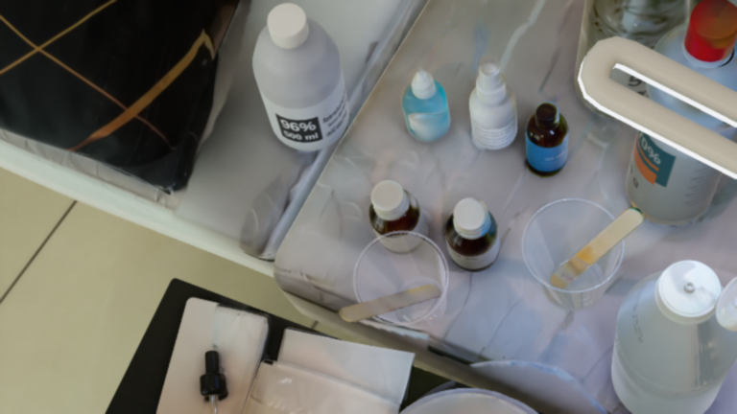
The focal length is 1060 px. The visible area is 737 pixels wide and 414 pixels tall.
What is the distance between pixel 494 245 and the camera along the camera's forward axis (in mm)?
833

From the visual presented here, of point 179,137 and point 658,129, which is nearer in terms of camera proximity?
point 658,129

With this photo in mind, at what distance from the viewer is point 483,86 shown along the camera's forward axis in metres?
0.848

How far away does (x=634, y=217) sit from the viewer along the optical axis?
2.452 ft

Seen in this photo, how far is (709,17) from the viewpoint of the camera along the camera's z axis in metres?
0.654

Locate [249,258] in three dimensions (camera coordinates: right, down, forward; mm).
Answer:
(-113, 48, 1001)

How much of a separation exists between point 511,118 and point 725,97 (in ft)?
1.167

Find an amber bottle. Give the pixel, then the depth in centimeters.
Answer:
[555, 146], 85.6 centimeters

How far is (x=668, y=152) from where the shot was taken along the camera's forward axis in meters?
0.754

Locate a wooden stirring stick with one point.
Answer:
[431,291]

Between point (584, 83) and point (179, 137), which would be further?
point (179, 137)

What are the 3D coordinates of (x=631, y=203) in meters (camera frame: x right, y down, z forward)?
(0.215, -0.003, 0.867)

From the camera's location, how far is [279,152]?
953mm

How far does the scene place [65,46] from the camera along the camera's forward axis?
2.976ft

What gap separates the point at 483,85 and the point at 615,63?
0.314m

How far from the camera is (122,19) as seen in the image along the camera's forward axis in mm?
914

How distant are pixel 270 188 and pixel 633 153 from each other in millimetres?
318

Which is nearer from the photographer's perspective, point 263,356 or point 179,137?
point 263,356

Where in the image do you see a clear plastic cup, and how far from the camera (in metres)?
(410, 261), 0.842 metres

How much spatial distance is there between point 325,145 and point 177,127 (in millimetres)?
136
